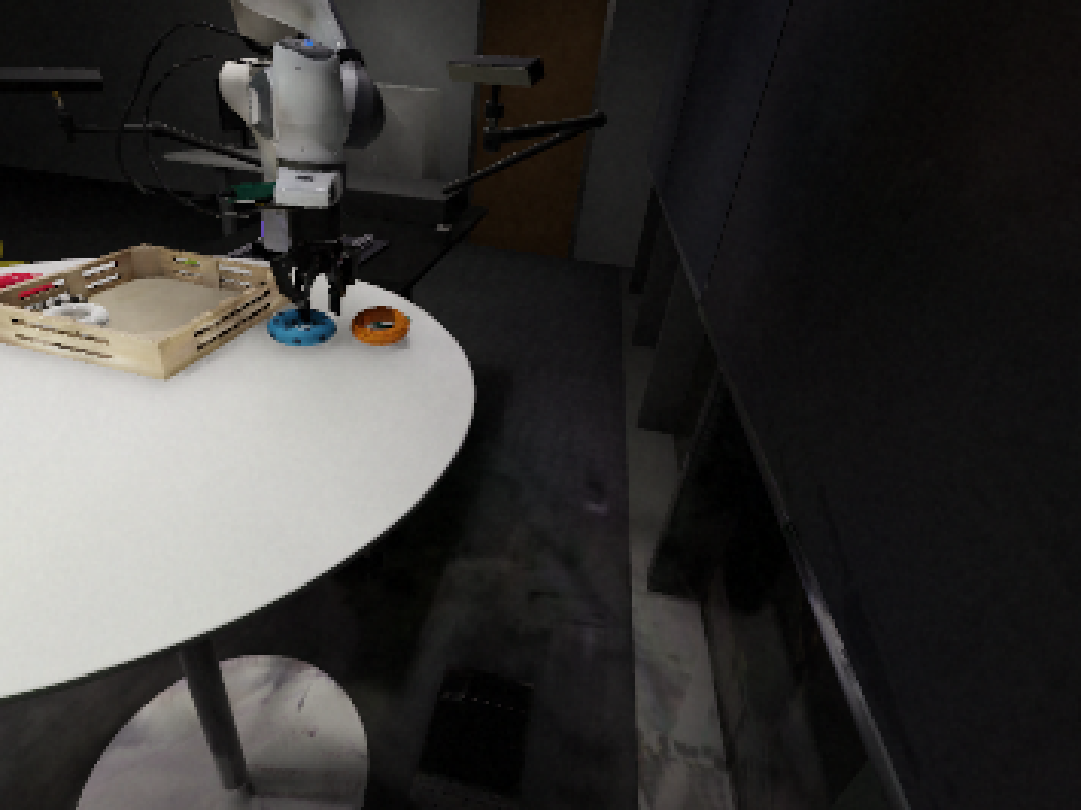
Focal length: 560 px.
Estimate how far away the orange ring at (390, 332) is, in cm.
83.1
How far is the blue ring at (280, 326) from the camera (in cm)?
77.6
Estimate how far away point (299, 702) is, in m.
1.408
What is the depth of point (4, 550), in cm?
45.2
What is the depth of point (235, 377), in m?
0.718
